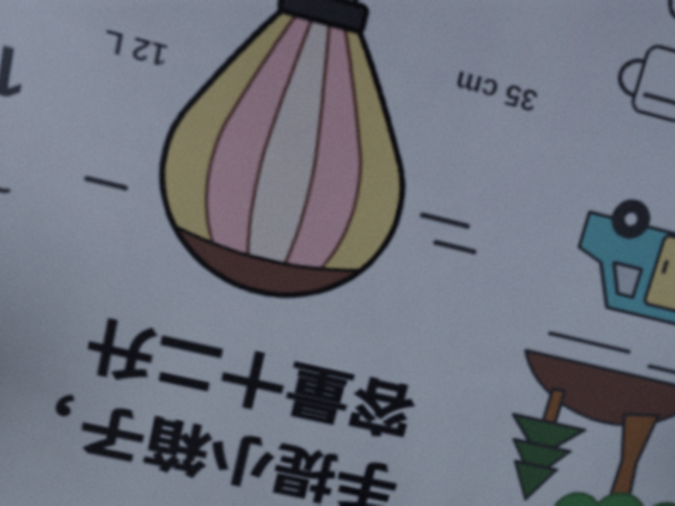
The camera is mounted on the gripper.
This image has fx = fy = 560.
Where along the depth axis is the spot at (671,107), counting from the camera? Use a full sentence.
The depth of the spot at (671,107) is 16.1cm.
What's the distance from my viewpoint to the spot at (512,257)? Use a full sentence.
The camera sees the spot at (512,257) at a depth of 16.7cm.
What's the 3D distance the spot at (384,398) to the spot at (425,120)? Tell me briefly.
Straight-line distance, the spot at (384,398) to the spot at (425,120): 8.6cm.
